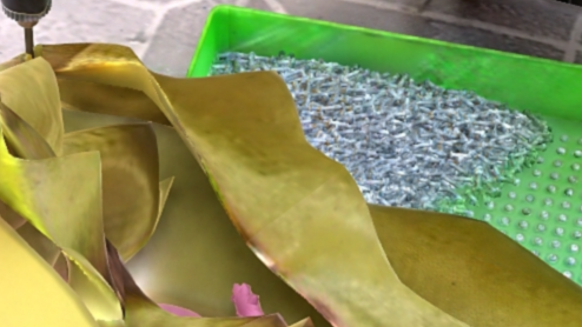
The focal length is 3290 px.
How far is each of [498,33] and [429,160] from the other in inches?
3.58

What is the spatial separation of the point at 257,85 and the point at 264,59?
12.2 centimetres

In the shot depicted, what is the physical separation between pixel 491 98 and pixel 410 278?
15.0 cm

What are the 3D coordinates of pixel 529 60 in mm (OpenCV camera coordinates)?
(93, -40, 1293)

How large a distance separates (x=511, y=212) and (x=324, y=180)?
12.3 cm

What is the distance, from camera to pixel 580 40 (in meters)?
1.35

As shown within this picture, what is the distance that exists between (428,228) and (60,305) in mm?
390

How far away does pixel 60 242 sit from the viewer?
1.01 meters

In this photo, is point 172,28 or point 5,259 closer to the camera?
point 5,259

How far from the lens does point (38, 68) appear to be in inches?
44.85

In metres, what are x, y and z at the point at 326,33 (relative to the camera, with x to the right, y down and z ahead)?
(0.014, -0.052, 1.309)

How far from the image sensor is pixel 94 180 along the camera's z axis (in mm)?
1021

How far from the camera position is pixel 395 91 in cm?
130.9

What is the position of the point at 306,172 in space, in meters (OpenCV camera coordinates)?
(0.006, 0.003, 1.179)

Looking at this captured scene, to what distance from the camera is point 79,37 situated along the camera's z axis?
135.4 cm

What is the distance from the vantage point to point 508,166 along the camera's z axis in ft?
4.24

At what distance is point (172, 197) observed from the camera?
1.22 m

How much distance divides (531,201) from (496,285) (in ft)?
0.34

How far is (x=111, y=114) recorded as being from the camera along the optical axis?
49.17 inches
